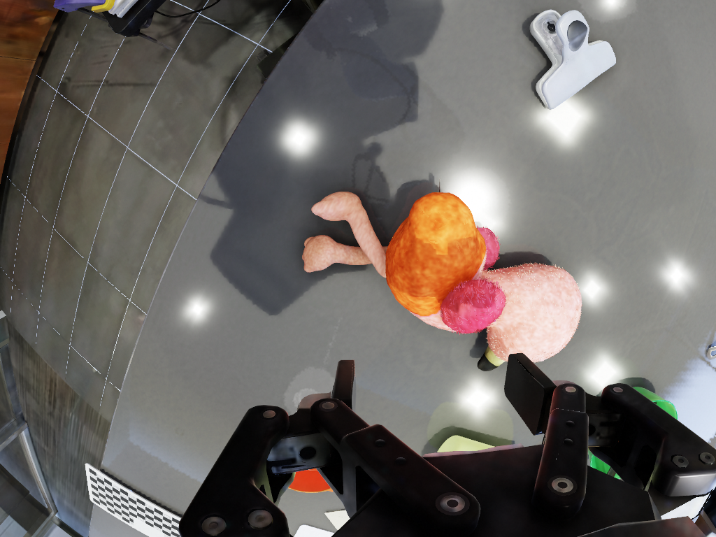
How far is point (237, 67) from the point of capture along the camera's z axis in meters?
1.107

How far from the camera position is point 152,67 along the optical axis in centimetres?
112.5

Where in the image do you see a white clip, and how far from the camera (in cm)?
(566,59), 21.9 cm

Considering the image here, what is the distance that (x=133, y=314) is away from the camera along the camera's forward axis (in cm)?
145.8

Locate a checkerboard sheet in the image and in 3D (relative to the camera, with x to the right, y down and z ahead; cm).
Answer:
[112, 496], at (-45.7, 42.3, 48.0)

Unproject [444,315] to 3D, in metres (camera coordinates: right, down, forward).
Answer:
(0.060, 0.033, 0.249)

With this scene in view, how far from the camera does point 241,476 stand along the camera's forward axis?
75 millimetres

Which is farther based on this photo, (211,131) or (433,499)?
(211,131)

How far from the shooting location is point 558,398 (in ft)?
0.344

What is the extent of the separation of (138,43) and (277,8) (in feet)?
2.005

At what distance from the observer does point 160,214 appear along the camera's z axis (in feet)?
4.261

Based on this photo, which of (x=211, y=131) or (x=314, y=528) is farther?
(x=211, y=131)

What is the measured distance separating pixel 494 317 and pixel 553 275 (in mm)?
64

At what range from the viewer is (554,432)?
0.081 m

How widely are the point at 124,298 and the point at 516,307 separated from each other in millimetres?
1682

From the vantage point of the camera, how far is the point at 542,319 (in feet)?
0.782

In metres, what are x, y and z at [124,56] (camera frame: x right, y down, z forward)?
(-0.963, -0.871, 1.117)

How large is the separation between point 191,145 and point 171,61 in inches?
14.00

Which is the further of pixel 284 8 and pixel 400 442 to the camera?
pixel 284 8
